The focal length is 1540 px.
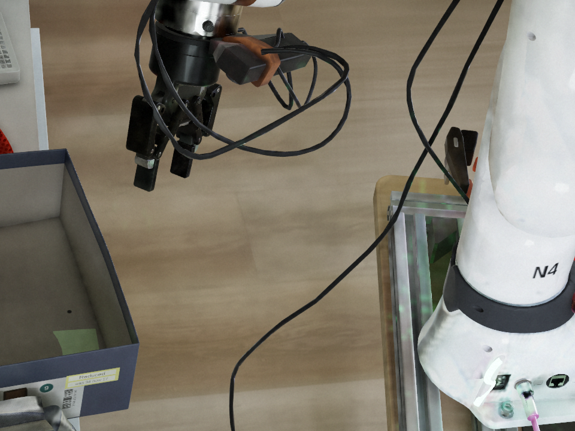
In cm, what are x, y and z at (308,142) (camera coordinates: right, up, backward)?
(3.9, 13.9, -294.8)

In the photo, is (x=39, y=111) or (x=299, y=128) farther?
(x=299, y=128)

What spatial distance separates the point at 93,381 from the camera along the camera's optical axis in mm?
1646

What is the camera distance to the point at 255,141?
2934mm

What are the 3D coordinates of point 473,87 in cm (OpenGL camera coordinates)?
(37.5, 25.8, -312.0)

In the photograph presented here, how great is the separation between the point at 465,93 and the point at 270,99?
399 mm

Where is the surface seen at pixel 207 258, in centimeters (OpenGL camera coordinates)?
(-14.0, -7.6, -270.5)

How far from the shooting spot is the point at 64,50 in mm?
3058

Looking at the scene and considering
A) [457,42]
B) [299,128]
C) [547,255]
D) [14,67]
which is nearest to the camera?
[547,255]

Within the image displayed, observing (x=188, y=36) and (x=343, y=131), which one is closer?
(x=188, y=36)

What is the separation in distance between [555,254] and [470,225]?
0.273 ft

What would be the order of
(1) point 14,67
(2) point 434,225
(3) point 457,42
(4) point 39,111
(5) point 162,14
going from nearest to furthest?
(5) point 162,14, (2) point 434,225, (1) point 14,67, (4) point 39,111, (3) point 457,42

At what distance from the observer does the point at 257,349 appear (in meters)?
2.573

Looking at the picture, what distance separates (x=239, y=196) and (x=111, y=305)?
1.109 metres

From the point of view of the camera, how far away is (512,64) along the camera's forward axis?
4.193 feet

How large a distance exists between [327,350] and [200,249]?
0.305 metres

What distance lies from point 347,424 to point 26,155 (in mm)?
889

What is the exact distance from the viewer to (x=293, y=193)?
284.5 cm

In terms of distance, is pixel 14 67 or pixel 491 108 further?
pixel 14 67

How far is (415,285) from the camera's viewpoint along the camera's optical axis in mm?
1694

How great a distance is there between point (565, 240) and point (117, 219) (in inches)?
56.86

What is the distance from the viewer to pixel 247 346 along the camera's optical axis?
2.575m

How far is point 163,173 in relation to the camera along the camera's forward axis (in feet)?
9.331
